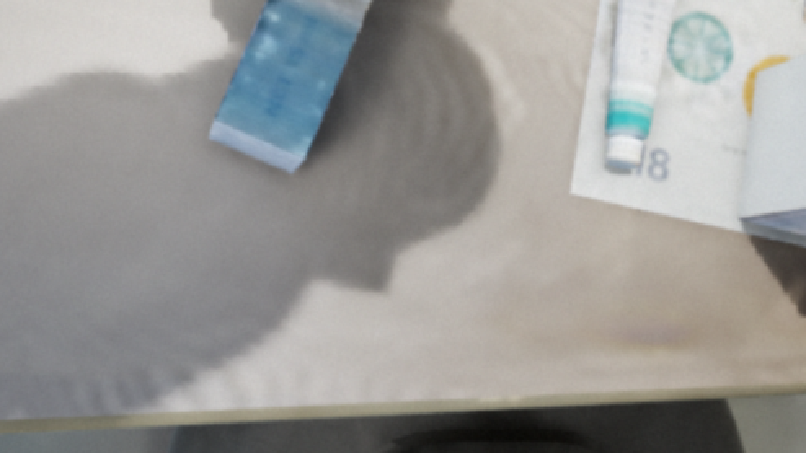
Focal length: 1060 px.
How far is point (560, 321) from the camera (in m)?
0.489
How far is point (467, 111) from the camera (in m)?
0.489
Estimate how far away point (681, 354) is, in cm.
50.2
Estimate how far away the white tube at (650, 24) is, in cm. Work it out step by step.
True size ~ 2.7 cm
Edge pixels: (616, 21), (670, 27)
Size in pixels = sqrt((670 - 616)**2 + (27 - 21)**2) = 54 px
Depth = focal length * true size / size in pixels = 1060 * 2.7 / 54 = 53.0 cm
